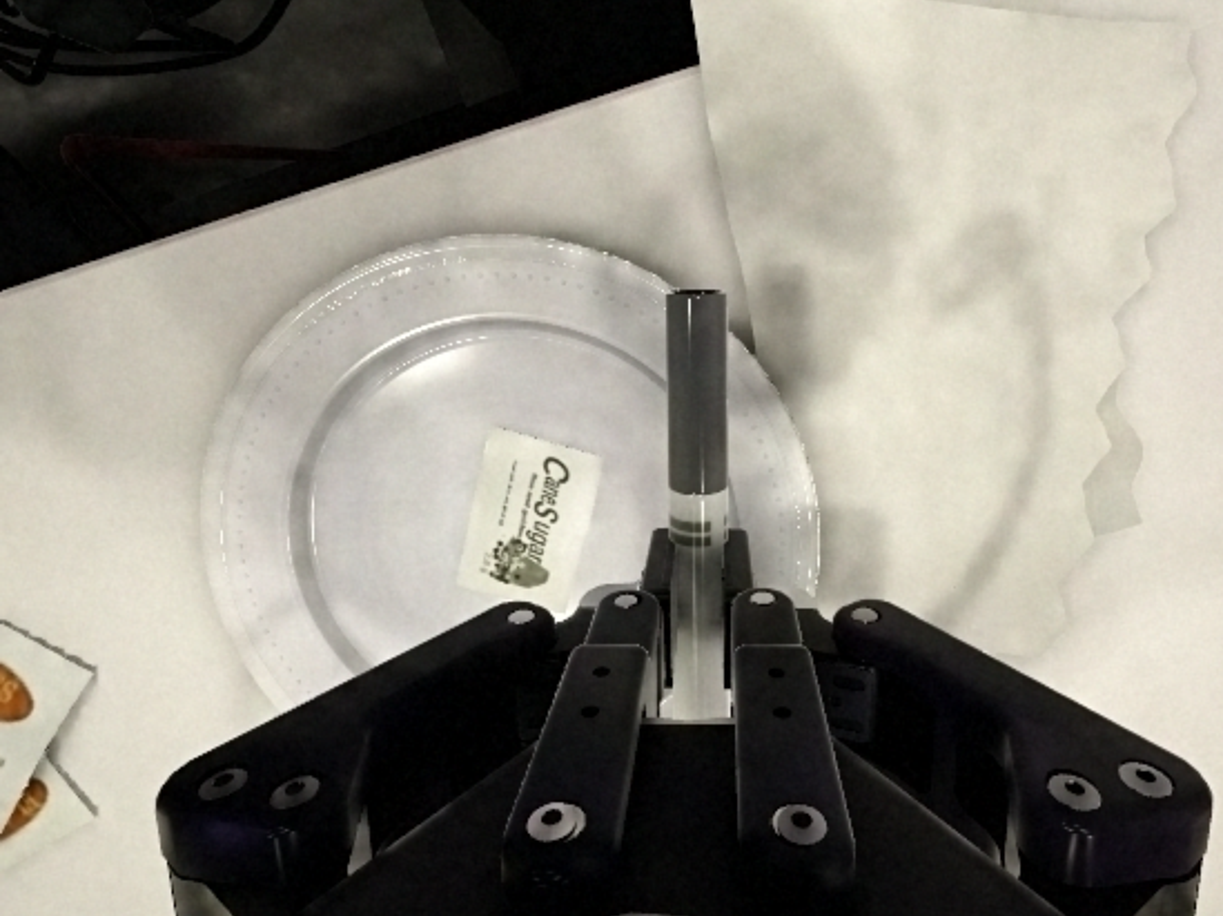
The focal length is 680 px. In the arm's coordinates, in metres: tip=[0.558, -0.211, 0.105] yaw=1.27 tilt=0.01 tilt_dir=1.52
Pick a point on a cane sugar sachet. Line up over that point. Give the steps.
Cane sugar sachet: at (535, 475)
Where the gripper would land: (701, 506)
Error right in the picture: about -0.052 m
Error up in the picture: about 0.011 m
Picture right, in the arm's axes = (cos(yaw), sin(yaw)) = (cos(1.27), sin(1.27)) = (0.296, 0.955)
Picture up, in the arm's axes = (-sin(yaw), cos(yaw)) = (-0.955, 0.296)
Move = error right * picture right + error up * picture up = -0.052 * (0.296, 0.955) + 0.011 * (-0.955, 0.296) = (-0.026, -0.046) m
Goal = tip + move = (0.558, -0.211) + (-0.026, -0.046) = (0.532, -0.257) m
Length of the move = sqrt((-0.026)^2 + (-0.046)^2) = 0.053 m
Lined up to begin with (within 0.02 m)? 0.053 >= 0.02, so no
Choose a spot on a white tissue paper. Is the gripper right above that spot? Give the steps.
White tissue paper: at (914, 163)
Where the gripper would land: (701, 506)
Error right in the picture: about 0.062 m
Error up in the picture: about 0.105 m
Picture right, in the arm's axes = (cos(yaw), sin(yaw)) = (cos(1.27), sin(1.27)) = (0.296, 0.955)
Picture up, in the arm's axes = (-sin(yaw), cos(yaw)) = (-0.955, 0.296)
Move = error right * picture right + error up * picture up = 0.062 * (0.296, 0.955) + 0.105 * (-0.955, 0.296) = (-0.082, 0.090) m
Goal = tip + move = (0.558, -0.211) + (-0.082, 0.090) = (0.476, -0.121) m
Length of the move = sqrt((-0.082)^2 + 0.090^2) = 0.122 m
Lined up (within 0.02 m)? 0.122 >= 0.02, so no
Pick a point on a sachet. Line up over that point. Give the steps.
Sachet: at (56, 816)
Where the gripper would land: (701, 506)
Error right in the picture: about -0.223 m
Error up in the picture: about -0.112 m
Picture right, in the arm's axes = (cos(yaw), sin(yaw)) = (cos(1.27), sin(1.27)) = (0.296, 0.955)
Picture up, in the arm's axes = (-sin(yaw), cos(yaw)) = (-0.955, 0.296)
Move = error right * picture right + error up * picture up = -0.223 * (0.296, 0.955) + (-0.112) * (-0.955, 0.296) = (0.041, -0.246) m
Goal = tip + move = (0.558, -0.211) + (0.041, -0.246) = (0.599, -0.457) m
Length of the move = sqrt(0.041^2 + (-0.246)^2) = 0.249 m
Lined up to begin with (within 0.02 m)? 0.249 >= 0.02, so no
